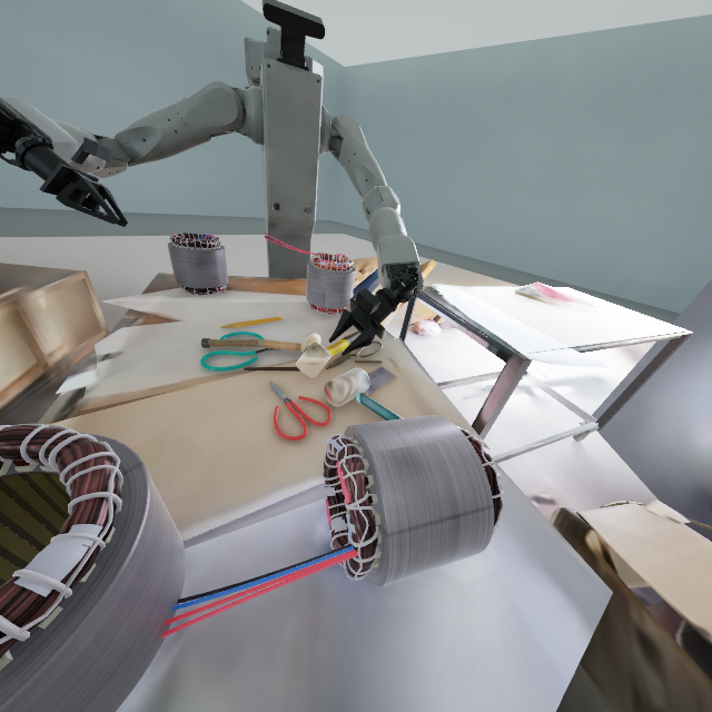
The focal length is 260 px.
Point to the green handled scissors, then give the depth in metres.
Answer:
(219, 352), 0.552 metres

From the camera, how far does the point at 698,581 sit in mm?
443

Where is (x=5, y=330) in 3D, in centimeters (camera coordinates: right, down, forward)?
(-160.9, -11.5, 119.1)

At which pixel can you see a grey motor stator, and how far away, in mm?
(322, 297), 763 mm

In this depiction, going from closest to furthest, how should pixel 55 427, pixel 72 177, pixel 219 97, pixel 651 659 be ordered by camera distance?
1. pixel 55 427
2. pixel 651 659
3. pixel 72 177
4. pixel 219 97

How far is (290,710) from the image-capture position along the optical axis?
7.85 inches

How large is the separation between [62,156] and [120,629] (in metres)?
0.935

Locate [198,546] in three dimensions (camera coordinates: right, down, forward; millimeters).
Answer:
(-167, 203, 276)

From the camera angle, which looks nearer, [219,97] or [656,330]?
[219,97]

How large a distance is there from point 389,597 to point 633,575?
28.68 inches

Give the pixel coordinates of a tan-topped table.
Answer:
(614,332)

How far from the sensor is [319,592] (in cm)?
25.9

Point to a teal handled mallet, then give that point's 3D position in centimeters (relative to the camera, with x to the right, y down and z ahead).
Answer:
[355, 377], at (-0.1, 4.0, 47.7)

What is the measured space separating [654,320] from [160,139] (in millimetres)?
2280

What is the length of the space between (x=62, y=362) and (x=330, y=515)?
2.027 meters

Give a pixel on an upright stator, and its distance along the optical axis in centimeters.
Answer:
(198, 263), 73.0 centimeters

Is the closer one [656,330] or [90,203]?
[90,203]

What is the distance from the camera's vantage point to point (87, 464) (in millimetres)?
154

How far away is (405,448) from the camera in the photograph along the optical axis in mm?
242

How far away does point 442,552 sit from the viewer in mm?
221

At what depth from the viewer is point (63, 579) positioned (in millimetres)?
121

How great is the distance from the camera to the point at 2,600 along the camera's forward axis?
0.108 m
